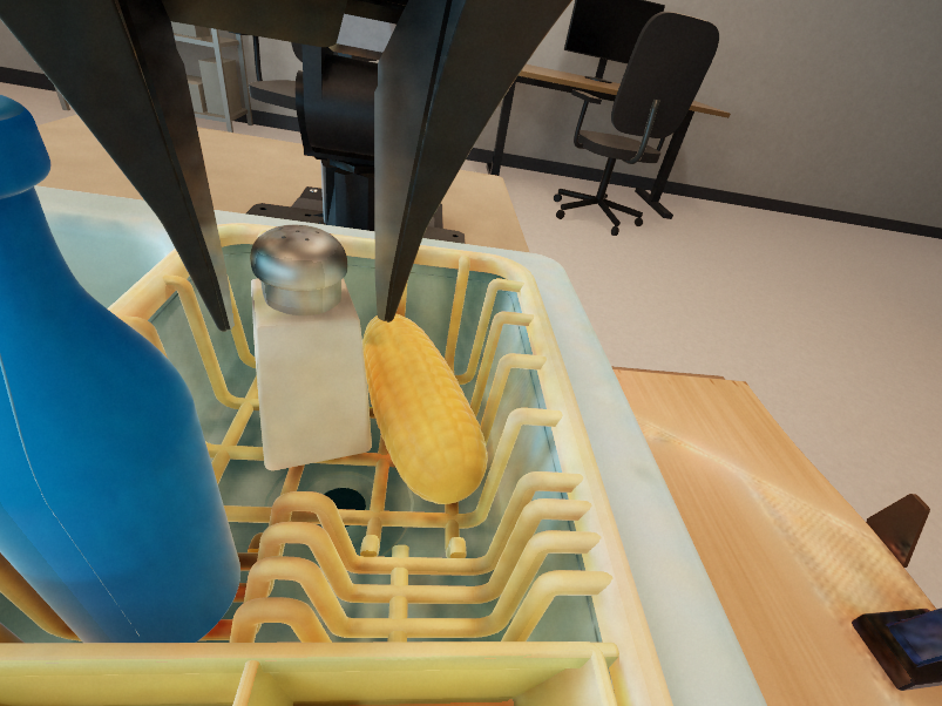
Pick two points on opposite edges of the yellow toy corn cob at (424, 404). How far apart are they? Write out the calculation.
True size ≈ 3.1 cm
Edge pixels: (377, 426), (461, 388)
Size in the image = √((461 - 377)² + (426 - 388)²) = 92 px
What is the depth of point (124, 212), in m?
0.184
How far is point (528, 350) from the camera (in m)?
0.161
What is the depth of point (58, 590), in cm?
7.3
